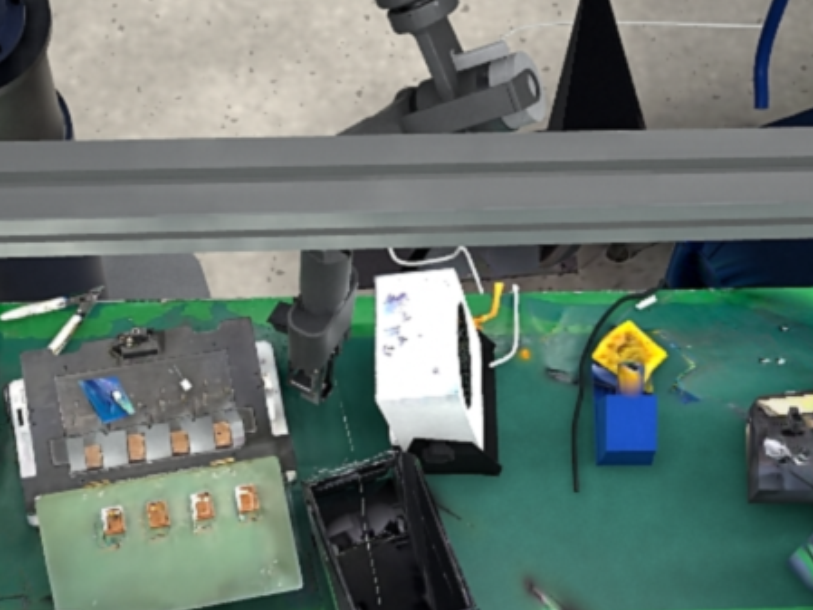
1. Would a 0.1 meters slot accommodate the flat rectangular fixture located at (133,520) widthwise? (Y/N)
N.
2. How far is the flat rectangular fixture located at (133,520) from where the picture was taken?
1.83 meters.
